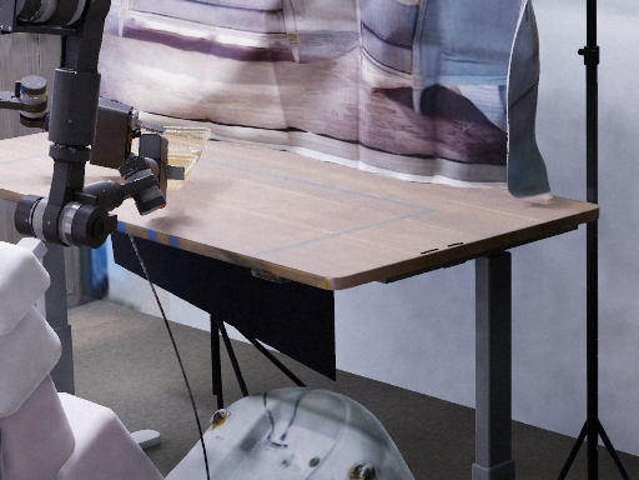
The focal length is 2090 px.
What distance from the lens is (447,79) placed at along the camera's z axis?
439.7cm

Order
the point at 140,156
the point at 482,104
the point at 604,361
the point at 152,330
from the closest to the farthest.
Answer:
the point at 140,156 < the point at 482,104 < the point at 604,361 < the point at 152,330

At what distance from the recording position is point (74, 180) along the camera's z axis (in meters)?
3.656

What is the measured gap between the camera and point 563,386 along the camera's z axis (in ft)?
17.834

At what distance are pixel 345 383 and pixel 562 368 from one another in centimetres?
73.9

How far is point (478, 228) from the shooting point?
408.2 centimetres

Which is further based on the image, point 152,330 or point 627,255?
point 152,330

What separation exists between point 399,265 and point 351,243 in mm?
166

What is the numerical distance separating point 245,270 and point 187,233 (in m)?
1.124

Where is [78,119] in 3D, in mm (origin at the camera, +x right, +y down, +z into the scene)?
(-418, -208, 3619)

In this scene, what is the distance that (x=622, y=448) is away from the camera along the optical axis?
5329 millimetres

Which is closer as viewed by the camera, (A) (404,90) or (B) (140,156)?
(B) (140,156)

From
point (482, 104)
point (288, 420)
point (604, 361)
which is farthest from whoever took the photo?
point (604, 361)

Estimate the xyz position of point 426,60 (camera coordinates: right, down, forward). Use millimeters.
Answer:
(225, -377, 4406)

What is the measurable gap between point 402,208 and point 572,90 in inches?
45.31

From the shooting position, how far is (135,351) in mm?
6236

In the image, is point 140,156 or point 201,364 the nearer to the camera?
point 140,156

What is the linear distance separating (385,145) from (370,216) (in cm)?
35.8

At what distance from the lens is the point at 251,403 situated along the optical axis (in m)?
4.991

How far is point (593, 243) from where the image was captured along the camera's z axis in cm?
441.9

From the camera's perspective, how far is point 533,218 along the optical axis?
414.9 centimetres

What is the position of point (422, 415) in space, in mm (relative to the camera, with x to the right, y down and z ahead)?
(277, 472, 5629)

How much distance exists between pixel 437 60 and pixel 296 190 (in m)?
0.403
